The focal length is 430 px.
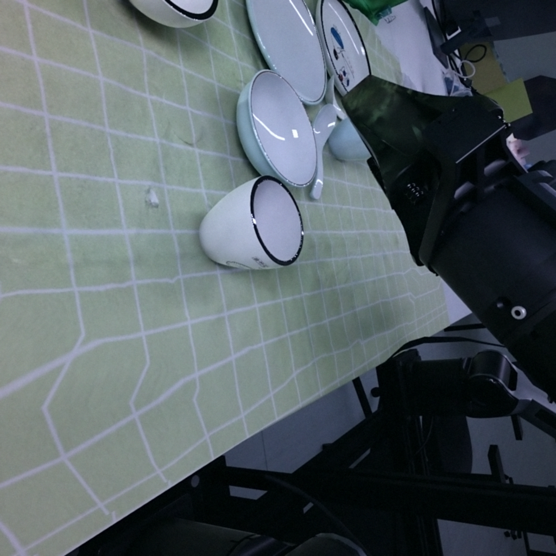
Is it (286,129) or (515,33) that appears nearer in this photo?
(286,129)

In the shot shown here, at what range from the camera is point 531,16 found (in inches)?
55.99

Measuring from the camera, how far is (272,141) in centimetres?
50.1

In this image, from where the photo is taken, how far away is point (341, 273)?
611mm

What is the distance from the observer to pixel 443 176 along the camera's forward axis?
16.0 centimetres

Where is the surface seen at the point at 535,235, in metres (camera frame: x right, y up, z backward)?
(0.101, 0.017, -0.168)

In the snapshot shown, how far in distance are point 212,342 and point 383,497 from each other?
0.27 metres

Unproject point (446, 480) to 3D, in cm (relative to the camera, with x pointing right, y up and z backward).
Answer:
(17.4, -21.0, -44.6)

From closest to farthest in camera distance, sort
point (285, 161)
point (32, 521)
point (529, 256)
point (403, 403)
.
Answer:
point (529, 256) < point (32, 521) < point (285, 161) < point (403, 403)

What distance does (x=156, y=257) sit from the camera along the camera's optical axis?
34.3 centimetres

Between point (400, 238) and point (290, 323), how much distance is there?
0.45m

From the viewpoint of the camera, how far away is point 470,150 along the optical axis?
5.67 inches

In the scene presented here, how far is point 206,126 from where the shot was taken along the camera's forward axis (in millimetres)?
419

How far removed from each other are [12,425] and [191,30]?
0.38 meters

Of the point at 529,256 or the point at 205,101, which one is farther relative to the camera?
the point at 205,101

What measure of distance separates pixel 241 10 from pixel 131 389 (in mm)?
448

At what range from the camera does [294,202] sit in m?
0.39
